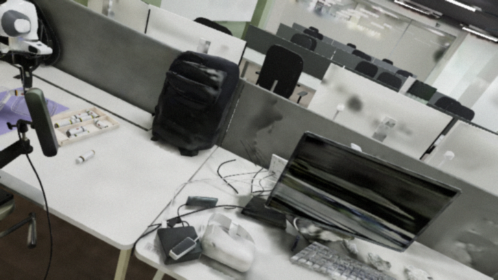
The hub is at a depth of 1037 millimetres.
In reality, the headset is 183 millimetres wide.
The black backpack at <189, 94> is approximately 355 millimetres in width.
